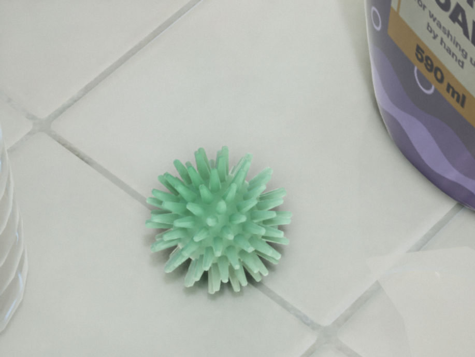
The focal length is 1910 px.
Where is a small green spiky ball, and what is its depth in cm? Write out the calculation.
Position in the image: (226, 214)
Edges: (145, 224), (292, 214)
Apparent size = √((292 - 145)² + (224 - 214)²) = 147 px
Actual size ≈ 4.0 cm
Depth = focal length × actual size / apparent size = 1910 × 4.0 / 147 = 52.0 cm
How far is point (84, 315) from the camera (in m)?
0.52
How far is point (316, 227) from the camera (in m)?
0.54
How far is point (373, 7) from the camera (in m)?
0.53
